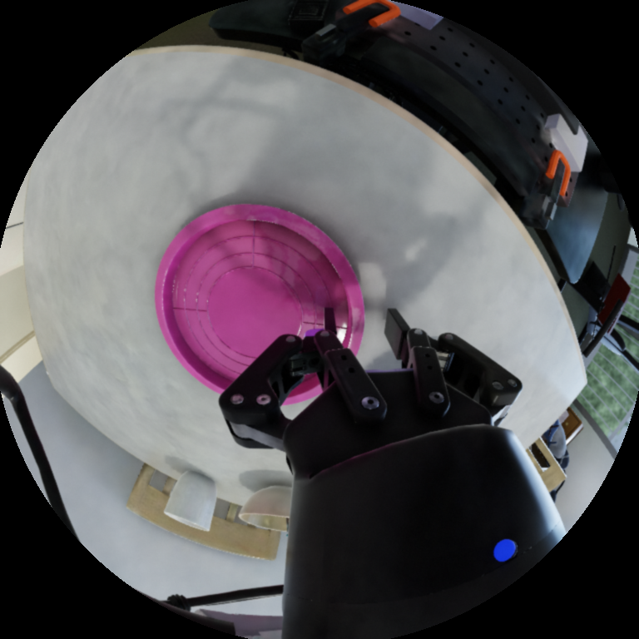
- how should u move the fingers to reach pixel [111, 247] (side, height, depth)
Answer in mm.
- 242 millimetres left; 73 millimetres up; 11 millimetres forward
- Estimate the sideways and vertical offset of pixel [224, 203] from the gripper's line of sight. Answer in mm.
- 102 millimetres left; 89 millimetres up
- Which vertical adjustment, up or down in the camera picture, aims the jaws straight at pixel [168, 157]?
- up
- Estimate how much forward motion is left before the fingertips come level with pixel [224, 203]. Answer in mm.
- about 11 millimetres
- gripper has to go left to reach pixel [168, 157]? Write 1 for yes and 0 for no.
- 1
